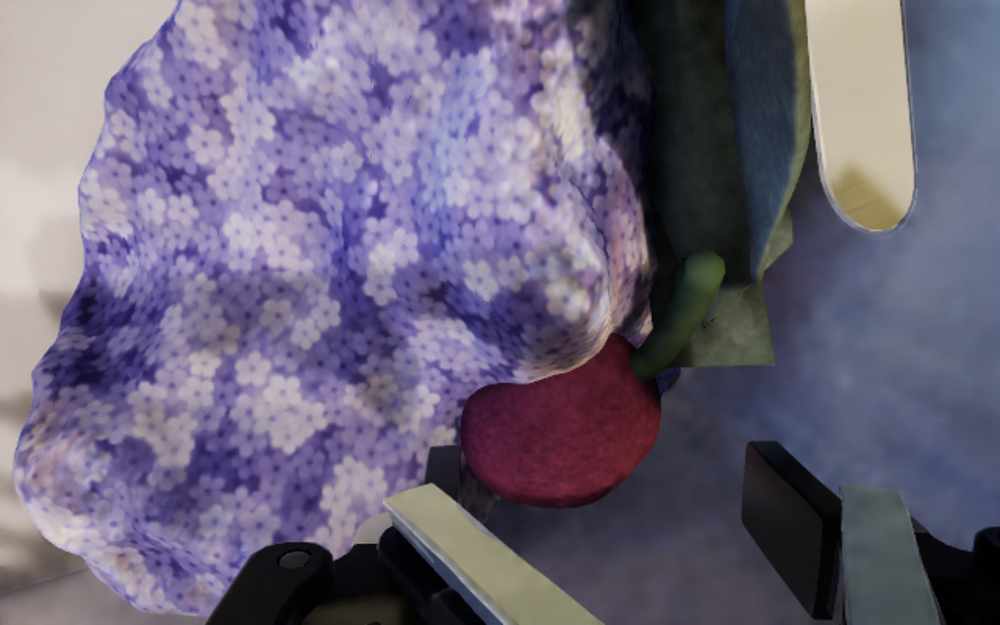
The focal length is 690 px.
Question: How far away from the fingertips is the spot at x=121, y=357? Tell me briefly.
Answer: Around 13.1 cm to the spot at x=121, y=357.

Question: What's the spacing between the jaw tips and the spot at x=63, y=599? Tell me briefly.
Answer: About 20.6 cm straight-line.

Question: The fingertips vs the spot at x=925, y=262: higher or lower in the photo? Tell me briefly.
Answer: The fingertips are lower in the photo.

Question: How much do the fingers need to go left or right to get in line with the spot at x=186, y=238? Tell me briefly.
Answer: Probably 11.1 cm left.

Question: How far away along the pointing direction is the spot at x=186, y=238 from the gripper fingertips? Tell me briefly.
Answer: Close to 3.9 cm.

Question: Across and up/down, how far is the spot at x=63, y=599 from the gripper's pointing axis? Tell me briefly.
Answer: Move 17.9 cm left and 7.7 cm down.

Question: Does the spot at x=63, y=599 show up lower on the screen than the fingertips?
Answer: Yes.

